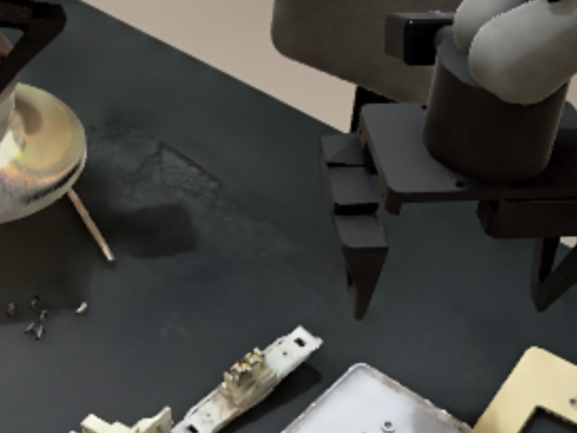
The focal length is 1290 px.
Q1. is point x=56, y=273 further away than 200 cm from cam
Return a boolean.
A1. false

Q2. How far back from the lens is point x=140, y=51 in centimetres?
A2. It's about 103.2 cm away.

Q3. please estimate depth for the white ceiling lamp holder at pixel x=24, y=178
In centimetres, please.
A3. Approximately 78.1 cm.

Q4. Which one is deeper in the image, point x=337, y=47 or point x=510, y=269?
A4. Point x=337, y=47 is more distant.

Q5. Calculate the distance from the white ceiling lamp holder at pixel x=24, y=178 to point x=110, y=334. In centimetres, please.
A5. approx 10.9 cm

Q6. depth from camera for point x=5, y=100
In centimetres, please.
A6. Approximately 77.6 cm.

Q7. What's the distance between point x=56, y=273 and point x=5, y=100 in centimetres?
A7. Roughly 11.9 cm in a straight line.

